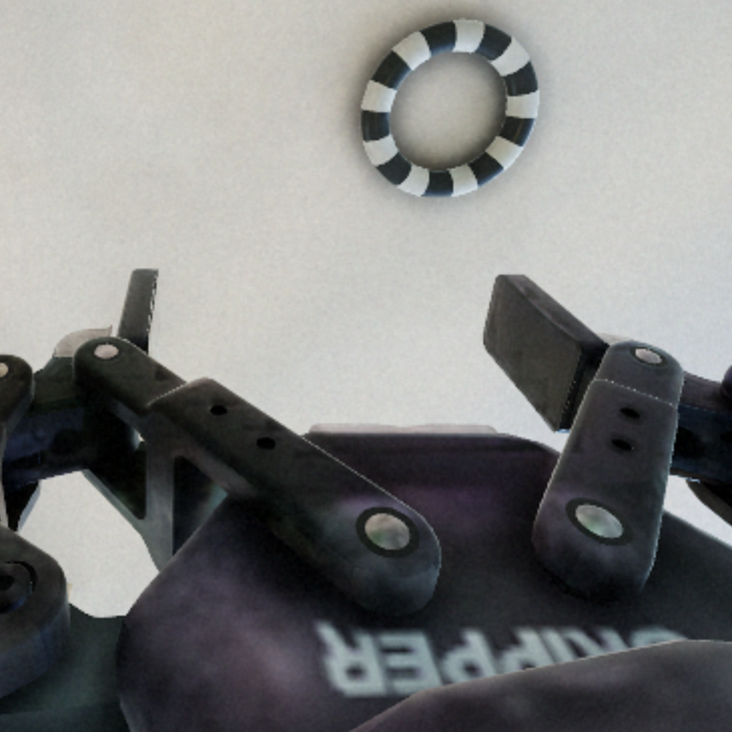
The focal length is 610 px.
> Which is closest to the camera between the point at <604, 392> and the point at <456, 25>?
the point at <604, 392>
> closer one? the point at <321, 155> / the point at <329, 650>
the point at <329, 650>
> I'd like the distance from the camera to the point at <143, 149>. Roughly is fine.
20 cm
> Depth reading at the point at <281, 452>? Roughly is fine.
8 cm
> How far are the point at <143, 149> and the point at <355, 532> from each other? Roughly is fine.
17 cm
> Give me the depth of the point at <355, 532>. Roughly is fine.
8 cm
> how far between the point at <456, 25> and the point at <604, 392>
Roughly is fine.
14 cm
